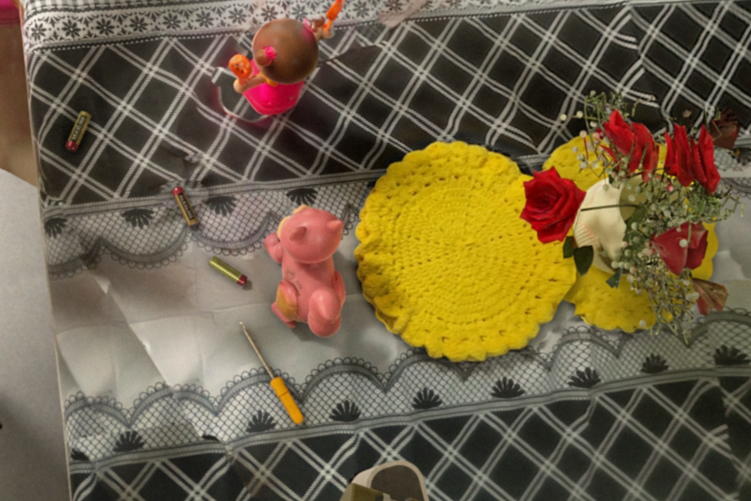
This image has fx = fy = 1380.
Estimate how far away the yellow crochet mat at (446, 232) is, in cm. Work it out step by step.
True span ≈ 27.8 cm
Opposite edges: (405, 155), (508, 350)
Span in pixels = √((508 − 405)² + (350 − 155)²) = 221 px
Distance from the camera = focal length × true span / span in pixels = 1380 × 27.8 / 221 = 173.6 cm
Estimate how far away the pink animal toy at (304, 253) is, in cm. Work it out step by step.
True span ≈ 14.1 cm
Opposite edges: (303, 204), (306, 322)
Span in pixels = √((306 − 303)² + (322 − 204)²) = 118 px
Distance from the camera = focal length × true span / span in pixels = 1380 × 14.1 / 118 = 164.9 cm
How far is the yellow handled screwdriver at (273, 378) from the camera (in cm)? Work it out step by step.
True span ≈ 13.7 cm
Opposite edges: (242, 322), (299, 423)
Span in pixels = √((299 − 242)² + (423 − 322)²) = 116 px
Distance from the camera = focal length × true span / span in pixels = 1380 × 13.7 / 116 = 163.0 cm
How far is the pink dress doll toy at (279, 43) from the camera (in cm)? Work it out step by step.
True span ≈ 7.8 cm
Opposite edges: (257, 31), (316, 64)
Span in pixels = √((316 − 257)² + (64 − 31)²) = 68 px
Distance from the camera = focal length × true span / span in pixels = 1380 × 7.8 / 68 = 158.3 cm
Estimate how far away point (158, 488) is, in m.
1.586
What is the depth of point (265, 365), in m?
1.643
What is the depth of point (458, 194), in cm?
175.8
